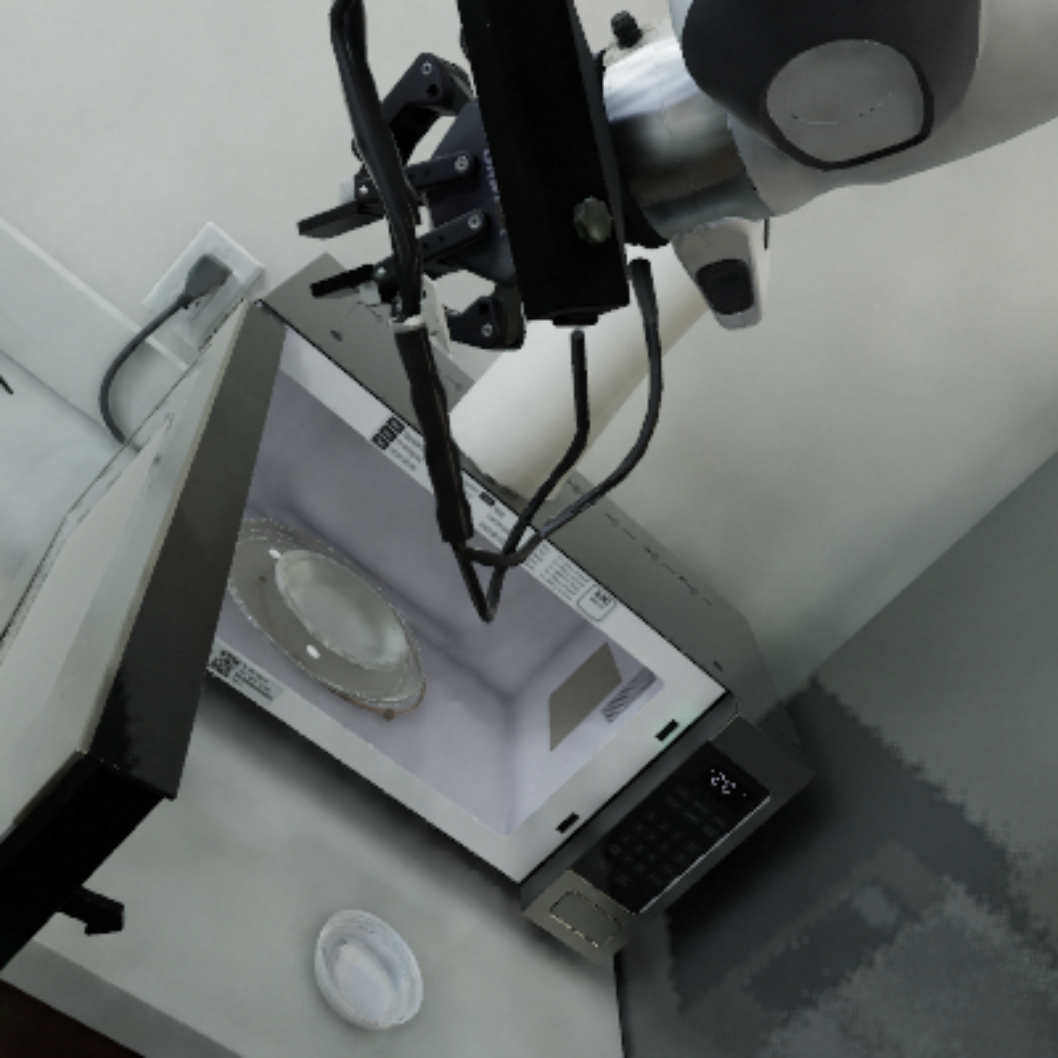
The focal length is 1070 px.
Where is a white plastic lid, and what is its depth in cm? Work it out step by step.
Location: (366, 982)
Endpoints: (322, 928), (412, 1018)
Size in the image = √((412 - 322)² + (1018 - 928)²) = 127 px
Real size ≈ 9.3 cm
Depth = focal length × real size / size in the image = 1070 × 9.3 / 127 = 78.4 cm
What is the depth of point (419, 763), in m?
0.967
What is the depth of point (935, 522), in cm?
126.1
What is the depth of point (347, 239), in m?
1.080
